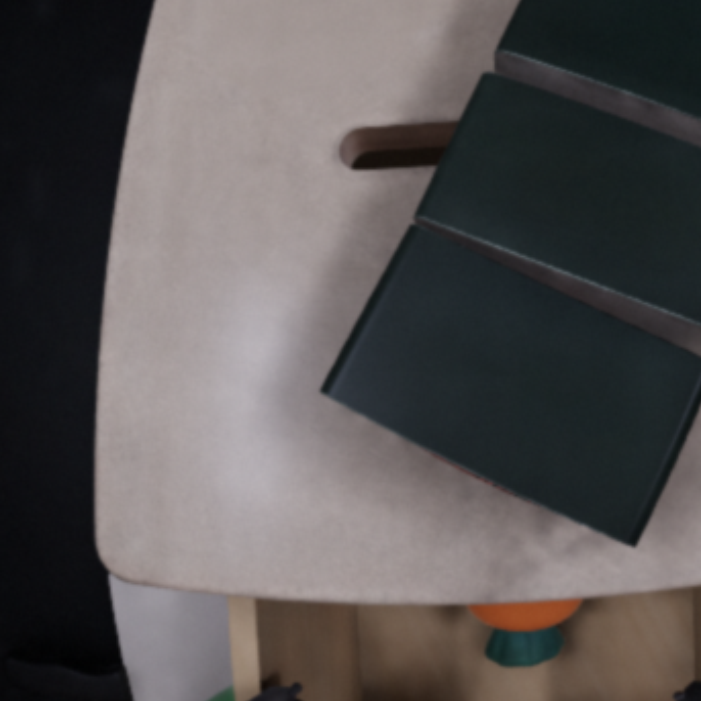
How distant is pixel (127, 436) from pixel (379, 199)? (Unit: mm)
59
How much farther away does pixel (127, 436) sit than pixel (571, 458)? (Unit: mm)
52
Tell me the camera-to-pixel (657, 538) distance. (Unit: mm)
94
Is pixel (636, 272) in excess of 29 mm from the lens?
Yep.
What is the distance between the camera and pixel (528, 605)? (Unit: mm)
154
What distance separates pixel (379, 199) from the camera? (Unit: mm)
112
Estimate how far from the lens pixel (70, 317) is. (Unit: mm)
250
